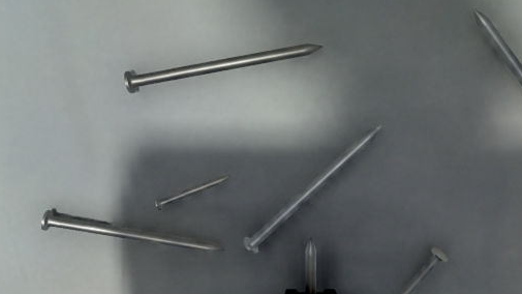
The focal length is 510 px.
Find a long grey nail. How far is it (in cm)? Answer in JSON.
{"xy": [255, 239], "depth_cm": 16.4}
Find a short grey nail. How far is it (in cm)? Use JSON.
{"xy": [195, 190], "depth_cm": 16.1}
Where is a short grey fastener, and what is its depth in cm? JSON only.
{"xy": [410, 286], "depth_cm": 17.2}
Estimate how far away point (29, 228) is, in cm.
16.8
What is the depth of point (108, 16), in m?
0.146
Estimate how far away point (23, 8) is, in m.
0.145
